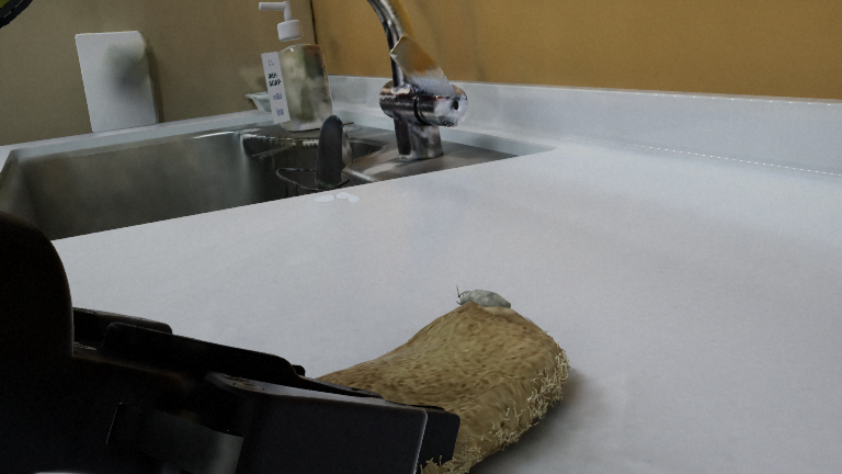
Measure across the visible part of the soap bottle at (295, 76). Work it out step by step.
Physical span ≈ 12.8 cm
Endpoints: (290, 46), (306, 129)
Span in the image = √((306 − 290)² + (129 − 46)²) = 85 px
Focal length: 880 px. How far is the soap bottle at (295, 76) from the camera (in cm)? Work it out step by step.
Depth = focal length × physical span ÷ span in the image = 880 × 12.8 ÷ 85 = 132.5 cm
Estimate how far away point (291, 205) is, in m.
0.699
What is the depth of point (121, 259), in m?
0.583
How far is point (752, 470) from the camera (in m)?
0.247
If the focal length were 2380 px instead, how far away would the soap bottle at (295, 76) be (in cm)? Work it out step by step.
Depth = focal length × physical span ÷ span in the image = 2380 × 12.8 ÷ 85 = 358.4 cm
